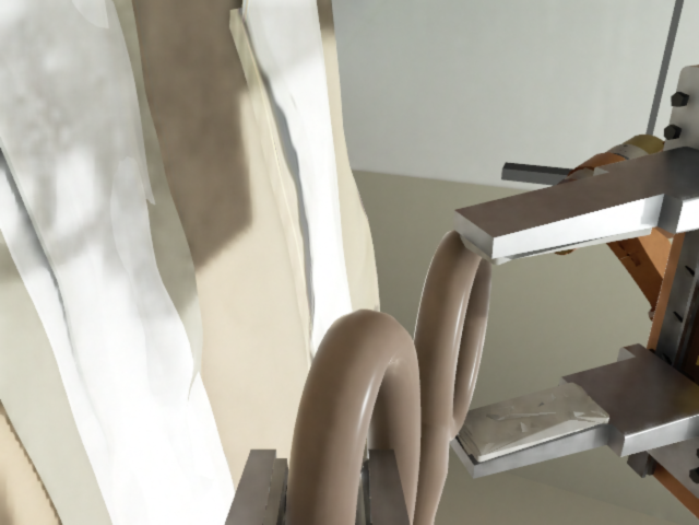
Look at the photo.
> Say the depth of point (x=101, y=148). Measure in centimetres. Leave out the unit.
21.4
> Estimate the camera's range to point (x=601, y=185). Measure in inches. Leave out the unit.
4.8
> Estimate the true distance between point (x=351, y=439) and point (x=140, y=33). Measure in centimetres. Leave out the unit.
21.5
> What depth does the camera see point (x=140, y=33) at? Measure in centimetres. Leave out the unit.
23.0
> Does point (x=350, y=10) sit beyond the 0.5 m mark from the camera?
yes
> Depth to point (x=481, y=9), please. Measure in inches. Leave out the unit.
40.9
